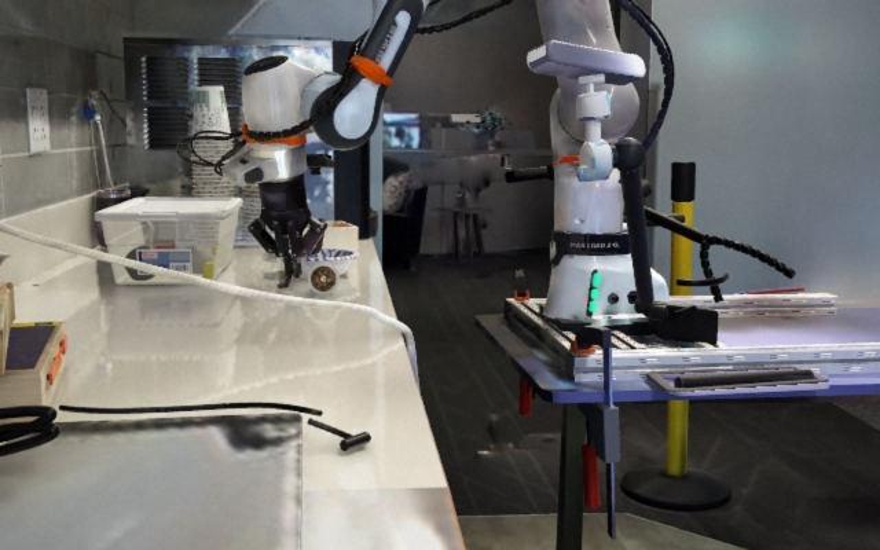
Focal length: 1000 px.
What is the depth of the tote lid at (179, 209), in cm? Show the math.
True size ≈ 23.5 cm
Endpoints: (101, 209), (237, 209)
Size in the image = 237 − 101 = 136 px
Distance from the camera = focal length × true size ÷ size in the image = 1000 × 23.5 ÷ 136 = 172.8 cm
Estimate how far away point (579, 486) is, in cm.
165.6
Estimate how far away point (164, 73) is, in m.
2.178
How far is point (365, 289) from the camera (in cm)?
161.7
